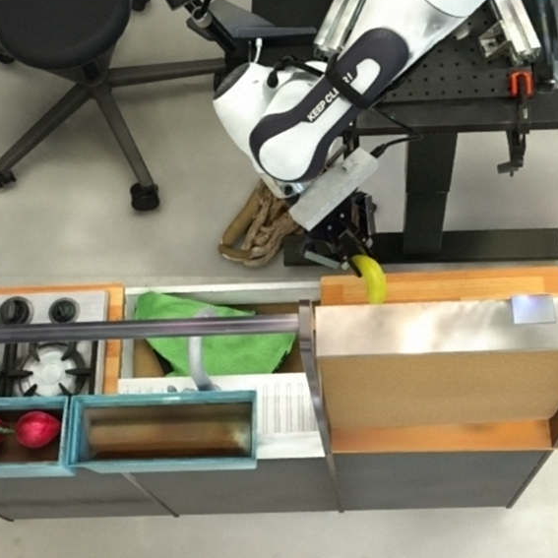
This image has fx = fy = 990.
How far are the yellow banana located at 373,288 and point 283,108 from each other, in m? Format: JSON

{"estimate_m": 0.34}

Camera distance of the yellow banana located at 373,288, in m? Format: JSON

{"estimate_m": 1.43}

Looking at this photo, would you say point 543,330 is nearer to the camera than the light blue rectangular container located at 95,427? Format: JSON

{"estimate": true}

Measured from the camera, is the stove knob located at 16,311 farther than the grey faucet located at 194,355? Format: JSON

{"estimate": true}

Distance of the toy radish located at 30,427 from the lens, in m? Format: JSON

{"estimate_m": 1.39}

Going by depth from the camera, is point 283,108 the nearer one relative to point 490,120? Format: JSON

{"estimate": true}

